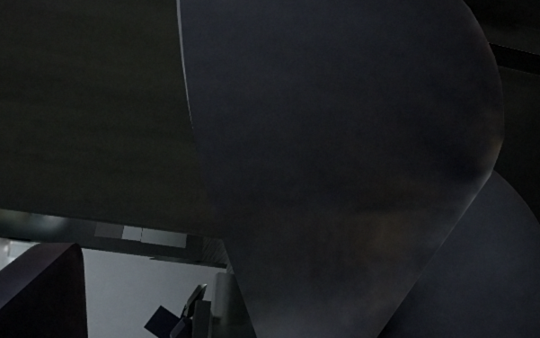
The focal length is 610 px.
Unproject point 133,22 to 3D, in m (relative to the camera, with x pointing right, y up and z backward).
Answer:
(-0.136, 0.146, -0.607)

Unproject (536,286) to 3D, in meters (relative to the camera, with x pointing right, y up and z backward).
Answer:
(0.074, -0.032, -0.167)

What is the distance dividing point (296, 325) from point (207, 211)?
29.16 inches

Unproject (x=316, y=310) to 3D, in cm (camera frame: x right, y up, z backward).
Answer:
(0.7, -2.0, -8.6)

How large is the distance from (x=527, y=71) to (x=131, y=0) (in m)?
0.427

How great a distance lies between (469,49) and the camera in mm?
45

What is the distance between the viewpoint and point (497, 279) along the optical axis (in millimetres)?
166

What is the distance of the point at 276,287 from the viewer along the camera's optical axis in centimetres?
7.3

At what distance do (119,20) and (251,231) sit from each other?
589 mm

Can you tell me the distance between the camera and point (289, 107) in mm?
40

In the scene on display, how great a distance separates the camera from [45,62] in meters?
0.639

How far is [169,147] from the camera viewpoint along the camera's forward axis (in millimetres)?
738

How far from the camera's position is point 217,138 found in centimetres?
4.1

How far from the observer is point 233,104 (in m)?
0.039

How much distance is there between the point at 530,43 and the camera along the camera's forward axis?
0.634 meters
